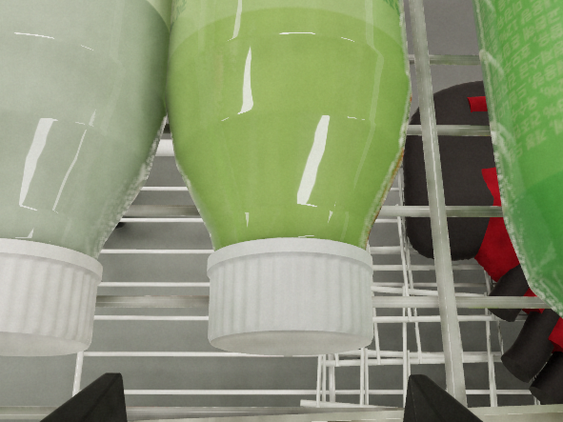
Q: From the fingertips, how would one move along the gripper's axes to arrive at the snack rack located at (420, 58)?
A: Head 4.2cm to the right, 4.4cm up and 8.5cm forward.
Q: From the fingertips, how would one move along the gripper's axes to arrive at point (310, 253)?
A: Head 0.8cm to the right, 2.6cm up and 0.7cm forward.
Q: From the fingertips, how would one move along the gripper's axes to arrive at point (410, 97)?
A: Head 2.9cm to the right, 4.6cm up and 3.8cm forward.
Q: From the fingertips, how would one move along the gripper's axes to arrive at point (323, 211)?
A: Head 1.0cm to the right, 3.1cm up and 1.3cm forward.
